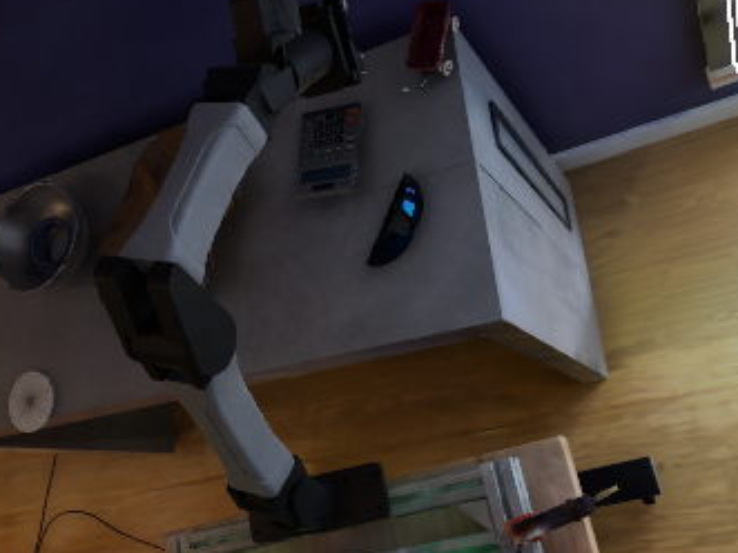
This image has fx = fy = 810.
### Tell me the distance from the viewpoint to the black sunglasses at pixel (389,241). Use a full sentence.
In this image, the depth of the black sunglasses at pixel (389,241) is roughly 3.6 ft.

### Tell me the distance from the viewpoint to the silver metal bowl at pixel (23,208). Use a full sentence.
In this image, the depth of the silver metal bowl at pixel (23,208) is roughly 4.6 ft.

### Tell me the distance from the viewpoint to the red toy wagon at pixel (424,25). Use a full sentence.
In this image, the depth of the red toy wagon at pixel (424,25) is roughly 3.8 ft.

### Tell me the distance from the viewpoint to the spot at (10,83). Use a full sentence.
In this image, the depth of the spot at (10,83) is roughly 4.0 ft.

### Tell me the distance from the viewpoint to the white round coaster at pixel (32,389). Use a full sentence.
In this image, the depth of the white round coaster at pixel (32,389) is roughly 4.5 ft.

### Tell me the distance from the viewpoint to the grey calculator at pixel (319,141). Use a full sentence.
In this image, the depth of the grey calculator at pixel (319,141) is roughly 4.0 ft.

